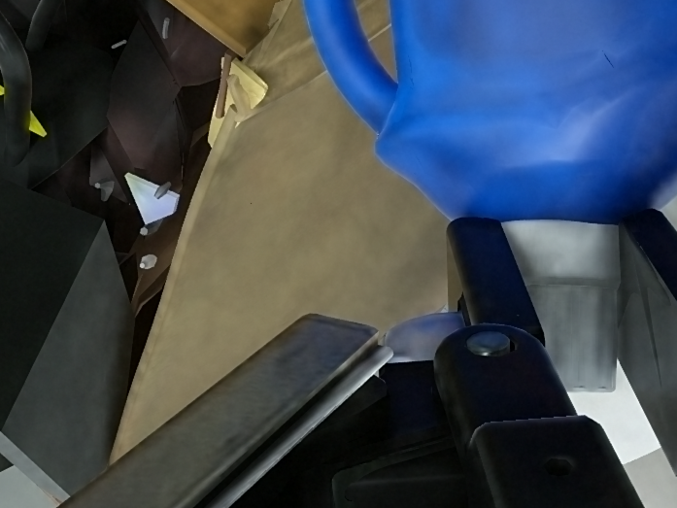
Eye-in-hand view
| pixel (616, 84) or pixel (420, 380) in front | pixel (420, 380) |
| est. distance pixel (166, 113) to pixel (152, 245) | 0.082m |
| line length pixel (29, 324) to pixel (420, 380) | 0.198m |
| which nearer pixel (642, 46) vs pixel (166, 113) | pixel (642, 46) |
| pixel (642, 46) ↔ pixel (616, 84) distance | 0.006m |
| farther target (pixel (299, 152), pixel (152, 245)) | pixel (152, 245) |
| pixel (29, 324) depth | 0.307m |
